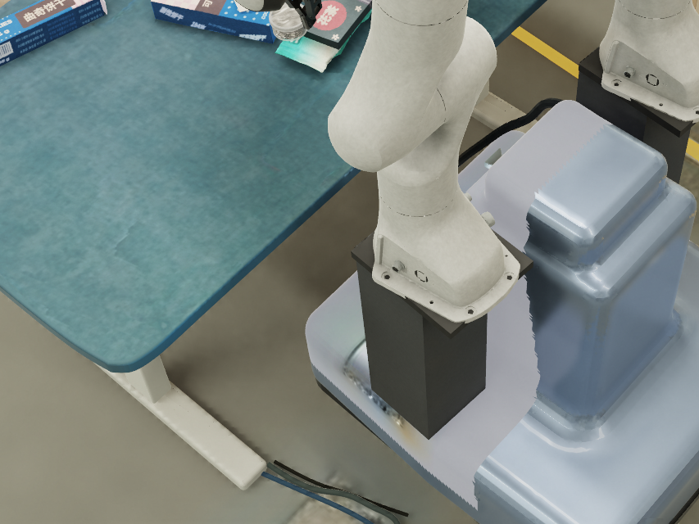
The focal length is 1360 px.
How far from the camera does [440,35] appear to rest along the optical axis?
1543 mm

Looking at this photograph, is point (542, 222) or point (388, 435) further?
point (388, 435)

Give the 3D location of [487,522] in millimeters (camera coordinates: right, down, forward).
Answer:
(241, 454, 2364)

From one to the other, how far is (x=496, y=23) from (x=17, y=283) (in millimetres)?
880

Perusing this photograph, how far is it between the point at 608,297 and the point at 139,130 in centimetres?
78.0

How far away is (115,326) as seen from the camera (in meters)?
1.958

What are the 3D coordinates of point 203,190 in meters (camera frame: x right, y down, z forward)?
(-0.225, -0.110, 2.086)

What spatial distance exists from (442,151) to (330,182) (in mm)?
342

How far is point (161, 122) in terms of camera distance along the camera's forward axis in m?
2.170

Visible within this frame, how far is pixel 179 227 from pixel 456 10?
0.688 m

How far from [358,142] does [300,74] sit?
59.1 cm

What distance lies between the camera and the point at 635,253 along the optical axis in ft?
6.630

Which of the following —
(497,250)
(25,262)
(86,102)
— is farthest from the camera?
(86,102)

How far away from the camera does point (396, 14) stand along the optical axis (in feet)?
4.980

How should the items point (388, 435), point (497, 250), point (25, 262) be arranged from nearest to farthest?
point (497, 250) < point (25, 262) < point (388, 435)

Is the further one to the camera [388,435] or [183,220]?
[388,435]

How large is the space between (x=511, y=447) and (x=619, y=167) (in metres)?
0.544

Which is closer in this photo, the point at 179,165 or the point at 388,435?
the point at 179,165

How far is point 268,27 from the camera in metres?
2.215

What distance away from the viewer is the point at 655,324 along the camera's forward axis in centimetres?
227.7

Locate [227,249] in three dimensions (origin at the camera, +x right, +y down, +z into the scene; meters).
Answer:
(-0.182, -0.019, 2.021)

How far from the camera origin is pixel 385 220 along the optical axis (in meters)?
1.893

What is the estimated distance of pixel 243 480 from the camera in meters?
2.597
